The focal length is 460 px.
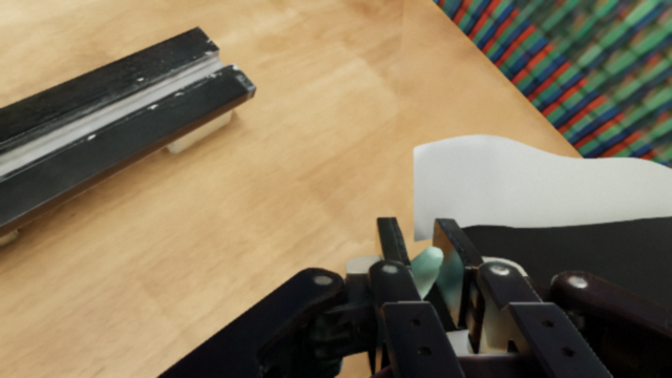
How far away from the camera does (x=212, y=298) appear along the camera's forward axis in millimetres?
326

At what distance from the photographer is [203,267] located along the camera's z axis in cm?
33.4

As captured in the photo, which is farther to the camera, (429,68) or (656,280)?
(429,68)

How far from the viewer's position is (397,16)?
1.729 ft

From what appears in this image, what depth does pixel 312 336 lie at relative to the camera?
122 millimetres

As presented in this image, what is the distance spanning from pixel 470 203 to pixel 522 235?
27 mm

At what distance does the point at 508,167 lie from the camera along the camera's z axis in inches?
8.20

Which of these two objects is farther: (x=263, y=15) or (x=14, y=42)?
(x=263, y=15)

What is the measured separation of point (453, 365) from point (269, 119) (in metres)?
0.348

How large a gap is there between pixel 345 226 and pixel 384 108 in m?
0.138

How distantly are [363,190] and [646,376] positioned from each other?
30.7cm

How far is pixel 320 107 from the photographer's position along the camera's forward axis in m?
0.433

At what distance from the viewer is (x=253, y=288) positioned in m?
0.339

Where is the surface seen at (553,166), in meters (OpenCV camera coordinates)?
(0.103, -0.011, 0.220)

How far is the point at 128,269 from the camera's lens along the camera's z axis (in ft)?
1.040

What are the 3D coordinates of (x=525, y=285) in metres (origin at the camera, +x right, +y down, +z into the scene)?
(0.048, 0.025, 0.118)

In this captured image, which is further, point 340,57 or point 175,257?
point 340,57

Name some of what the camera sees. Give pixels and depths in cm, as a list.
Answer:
- black grooved bar (59, 147): 28.1 cm
